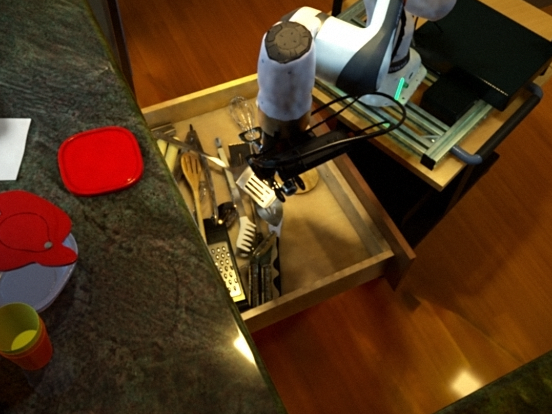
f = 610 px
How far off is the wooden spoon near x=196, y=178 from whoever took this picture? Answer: 4.6 ft
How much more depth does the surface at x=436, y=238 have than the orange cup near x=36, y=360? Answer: 4.2 ft
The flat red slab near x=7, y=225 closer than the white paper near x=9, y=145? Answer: Yes
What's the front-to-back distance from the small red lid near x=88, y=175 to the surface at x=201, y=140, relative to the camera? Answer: 0.9 ft
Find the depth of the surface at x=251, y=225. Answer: 4.4 ft
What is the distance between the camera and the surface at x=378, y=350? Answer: 6.6 ft
